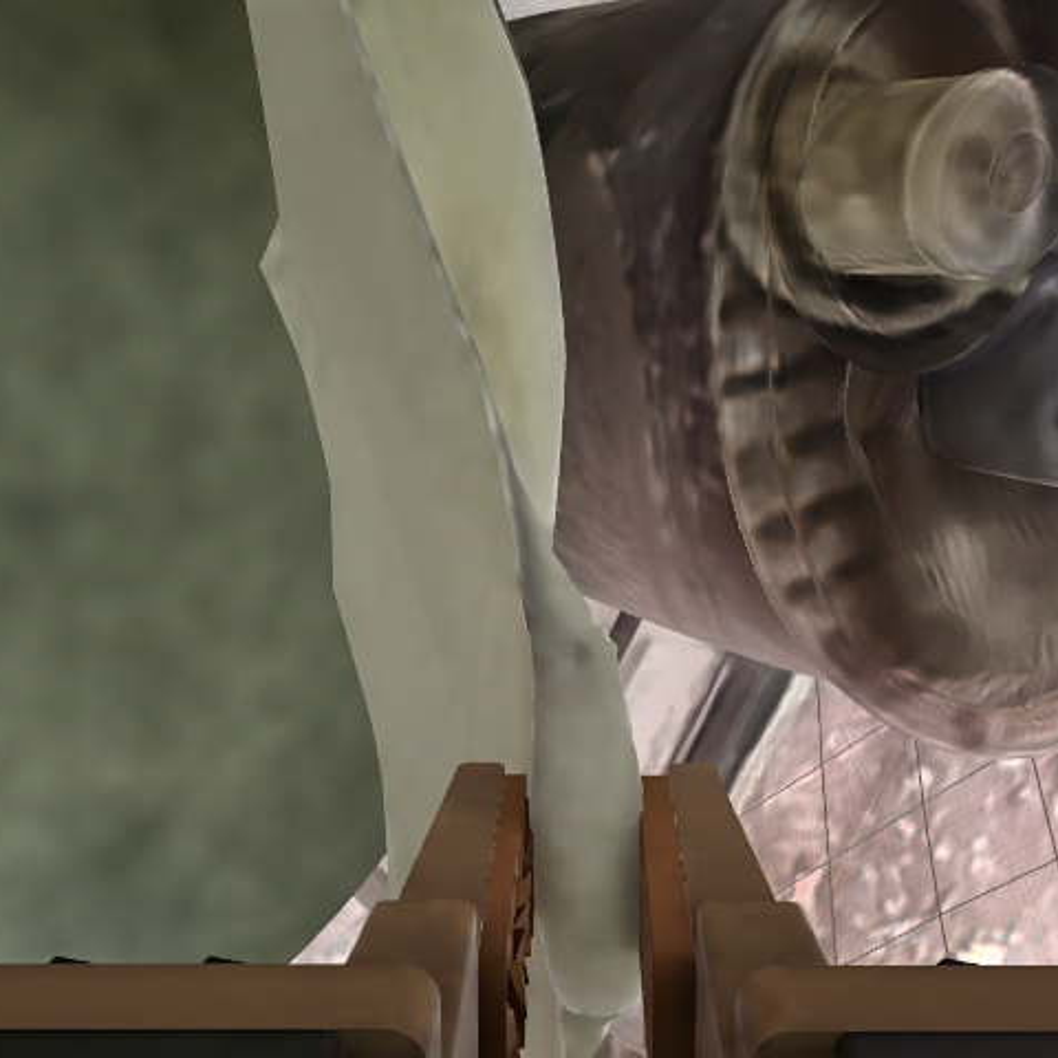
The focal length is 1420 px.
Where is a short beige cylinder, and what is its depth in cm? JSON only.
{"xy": [900, 201], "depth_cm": 46.2}
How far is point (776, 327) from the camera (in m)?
0.525
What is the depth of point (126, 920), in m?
0.387
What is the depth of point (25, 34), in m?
0.335
